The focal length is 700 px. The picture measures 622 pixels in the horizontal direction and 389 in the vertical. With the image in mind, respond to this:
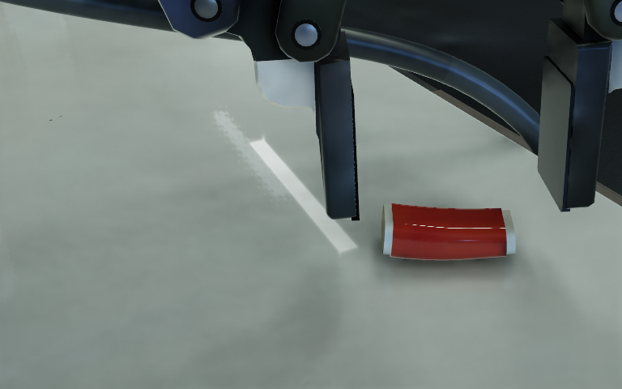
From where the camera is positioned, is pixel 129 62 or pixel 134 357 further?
pixel 129 62

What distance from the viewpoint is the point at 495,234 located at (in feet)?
0.531

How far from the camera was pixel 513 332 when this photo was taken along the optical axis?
145mm

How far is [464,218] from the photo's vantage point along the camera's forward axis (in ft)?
0.549

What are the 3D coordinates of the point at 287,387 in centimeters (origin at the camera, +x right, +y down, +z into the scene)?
(-0.5, 3.7, 13.6)

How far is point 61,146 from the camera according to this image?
242 millimetres

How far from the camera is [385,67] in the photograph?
289 millimetres

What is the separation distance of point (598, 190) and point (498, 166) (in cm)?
180.8

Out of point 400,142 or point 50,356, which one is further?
point 400,142

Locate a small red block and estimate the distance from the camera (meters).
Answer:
(415, 230), 0.163 meters

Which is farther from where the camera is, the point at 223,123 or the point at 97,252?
the point at 223,123

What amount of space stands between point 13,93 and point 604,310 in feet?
0.800

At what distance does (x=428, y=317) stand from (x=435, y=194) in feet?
0.175

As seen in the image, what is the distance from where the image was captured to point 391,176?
0.679 feet

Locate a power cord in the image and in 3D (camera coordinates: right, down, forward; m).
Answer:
[402, 59], at (0.027, -0.040, 0.207)

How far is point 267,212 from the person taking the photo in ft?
0.635

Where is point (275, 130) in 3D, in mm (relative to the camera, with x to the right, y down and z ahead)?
(-12, -22, 241)

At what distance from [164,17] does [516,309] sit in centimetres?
11.8

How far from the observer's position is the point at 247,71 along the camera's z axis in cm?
29.6
